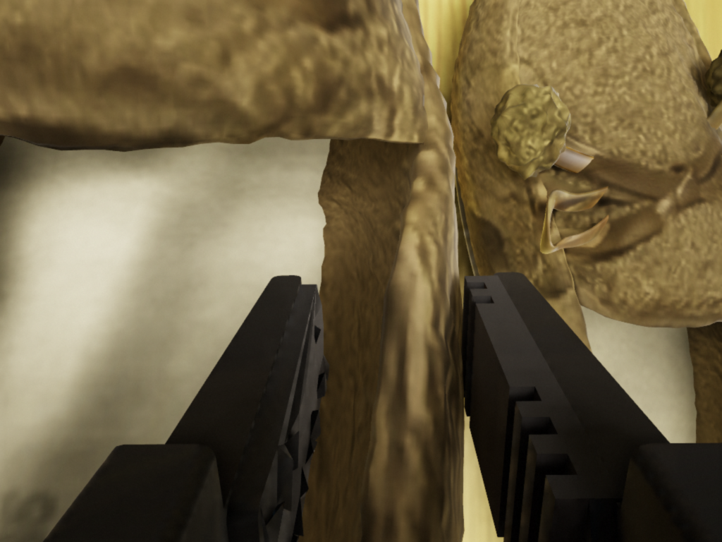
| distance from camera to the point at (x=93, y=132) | 2 inches |
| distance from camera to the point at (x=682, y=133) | 5 inches |
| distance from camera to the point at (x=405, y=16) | 4 inches |
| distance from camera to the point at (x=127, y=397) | 3 inches |
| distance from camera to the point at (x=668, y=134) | 5 inches |
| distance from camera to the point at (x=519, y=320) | 2 inches |
